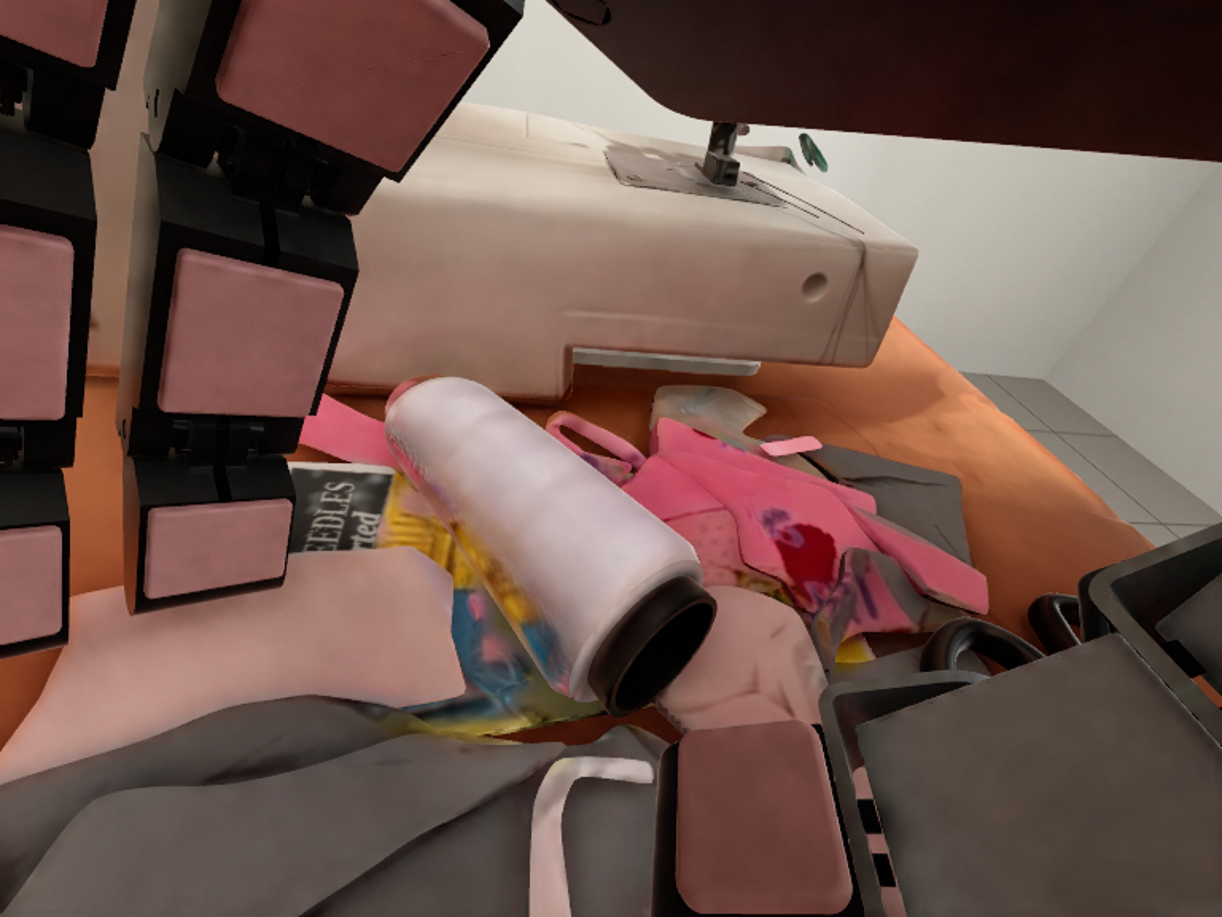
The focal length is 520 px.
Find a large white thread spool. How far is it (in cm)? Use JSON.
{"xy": [570, 572], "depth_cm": 10.9}
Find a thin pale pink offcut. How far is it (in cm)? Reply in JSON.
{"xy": [554, 785], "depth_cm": 10.2}
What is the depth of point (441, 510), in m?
0.136
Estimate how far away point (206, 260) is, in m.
0.079
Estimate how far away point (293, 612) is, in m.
0.128
